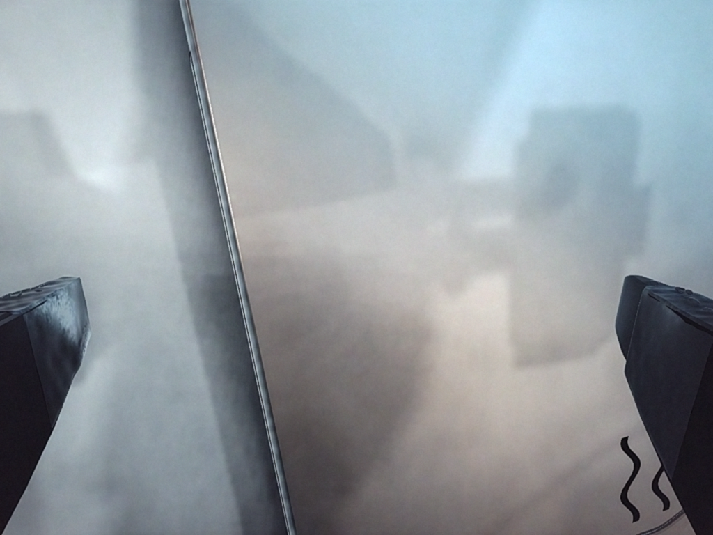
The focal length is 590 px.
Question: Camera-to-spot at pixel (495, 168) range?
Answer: 13.7 centimetres

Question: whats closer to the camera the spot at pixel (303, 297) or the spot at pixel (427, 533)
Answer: the spot at pixel (303, 297)

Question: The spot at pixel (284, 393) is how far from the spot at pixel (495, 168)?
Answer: 7.2 centimetres

